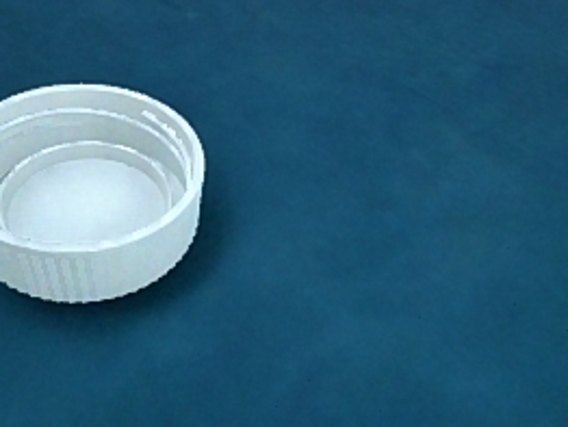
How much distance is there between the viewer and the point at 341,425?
63 mm

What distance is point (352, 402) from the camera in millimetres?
65

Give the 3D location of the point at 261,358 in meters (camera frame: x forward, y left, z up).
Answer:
(0.067, 0.003, -0.018)

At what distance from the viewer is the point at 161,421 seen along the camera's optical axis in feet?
0.198

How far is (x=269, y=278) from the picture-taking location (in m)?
0.076

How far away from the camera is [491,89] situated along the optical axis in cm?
11.7

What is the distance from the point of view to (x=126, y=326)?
0.067 metres

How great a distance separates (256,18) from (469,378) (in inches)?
3.35

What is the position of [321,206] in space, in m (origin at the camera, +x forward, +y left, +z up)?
(0.086, -0.006, 0.001)

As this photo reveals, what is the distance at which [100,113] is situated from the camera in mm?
80

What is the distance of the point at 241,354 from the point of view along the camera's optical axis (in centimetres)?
6.7

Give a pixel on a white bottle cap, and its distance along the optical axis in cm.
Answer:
(66,224), 7.4 cm
